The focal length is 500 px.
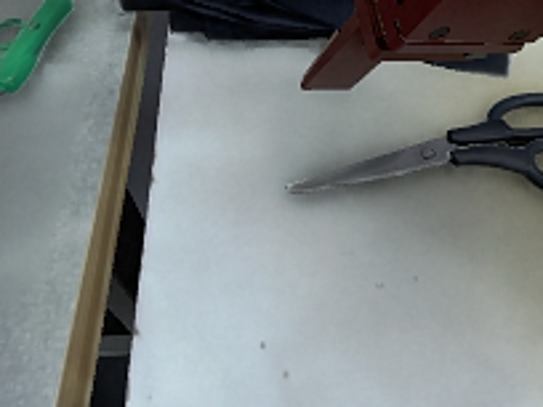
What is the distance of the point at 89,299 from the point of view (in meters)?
0.28

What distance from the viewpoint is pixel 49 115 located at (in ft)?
1.05

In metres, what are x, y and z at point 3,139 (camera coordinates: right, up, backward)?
(-0.170, 0.042, -0.312)

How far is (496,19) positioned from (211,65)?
0.727 feet

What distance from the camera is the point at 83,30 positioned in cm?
35.9

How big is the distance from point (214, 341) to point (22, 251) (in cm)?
12.0

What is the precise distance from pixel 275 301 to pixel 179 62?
16.6cm

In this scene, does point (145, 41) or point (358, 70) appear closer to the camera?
point (358, 70)

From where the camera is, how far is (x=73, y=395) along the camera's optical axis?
257mm

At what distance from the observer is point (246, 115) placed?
0.970 feet

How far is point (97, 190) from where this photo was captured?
0.29 meters

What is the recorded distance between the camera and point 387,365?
233mm

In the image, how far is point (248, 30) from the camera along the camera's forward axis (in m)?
0.32

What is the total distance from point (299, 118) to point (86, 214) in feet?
0.44

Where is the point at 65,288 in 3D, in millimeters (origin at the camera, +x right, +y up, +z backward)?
(-106, -41, -264)

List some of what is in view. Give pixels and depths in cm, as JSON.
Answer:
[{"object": "black handled scissors", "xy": [459, 150], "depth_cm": 27.3}, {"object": "green thread snips", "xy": [17, 65], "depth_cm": 32.4}]
